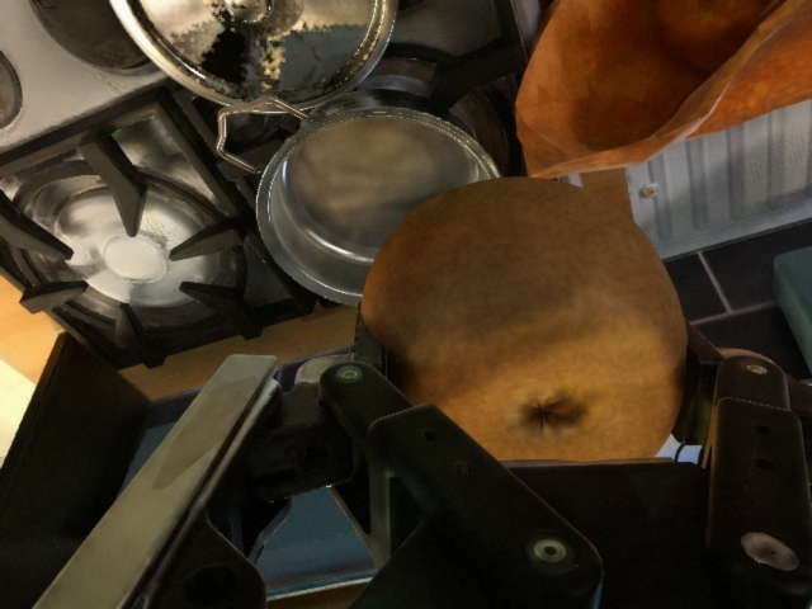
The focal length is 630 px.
Q: how far are the fingertips from the steel pan seen at (343, 171)?

around 125mm

